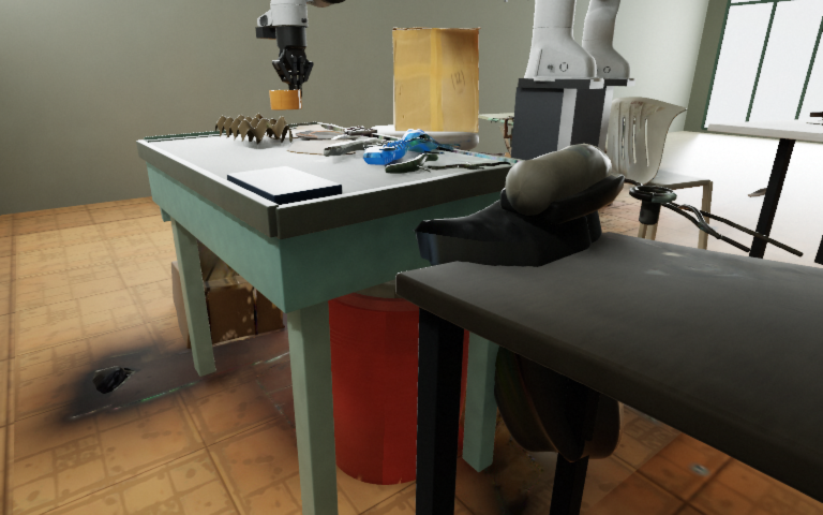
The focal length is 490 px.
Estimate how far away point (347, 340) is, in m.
0.955
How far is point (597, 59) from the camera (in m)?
1.816
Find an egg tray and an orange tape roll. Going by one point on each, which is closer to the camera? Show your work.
Egg tray: pixel (279, 129), depth ≈ 111.1 cm
Orange tape roll: pixel (283, 99), depth ≈ 123.3 cm
Comparison: 111.1 < 123.3
Closer to the camera: egg tray
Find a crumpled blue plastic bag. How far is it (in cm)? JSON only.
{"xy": [416, 138], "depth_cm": 94.4}
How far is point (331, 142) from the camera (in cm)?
114.7
